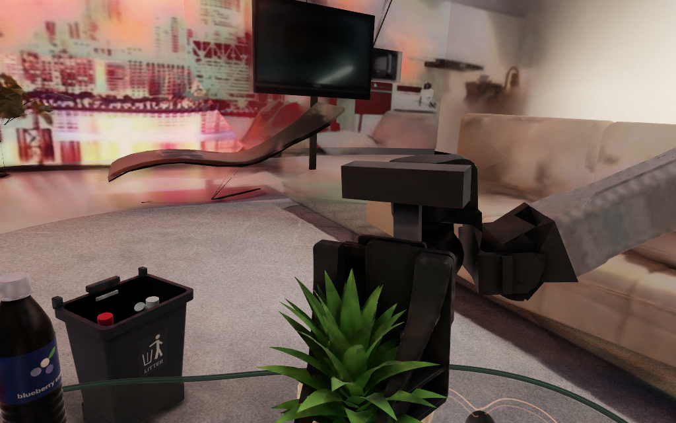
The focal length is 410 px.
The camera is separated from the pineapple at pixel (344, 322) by 257 mm.
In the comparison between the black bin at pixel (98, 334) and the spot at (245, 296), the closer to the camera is the black bin at pixel (98, 334).
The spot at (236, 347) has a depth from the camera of 1378 mm.
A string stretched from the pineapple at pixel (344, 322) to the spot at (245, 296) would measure 1561 mm.
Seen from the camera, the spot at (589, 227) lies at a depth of 330 mm.
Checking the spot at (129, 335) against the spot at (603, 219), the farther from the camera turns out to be the spot at (129, 335).
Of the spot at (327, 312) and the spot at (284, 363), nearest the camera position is the spot at (327, 312).
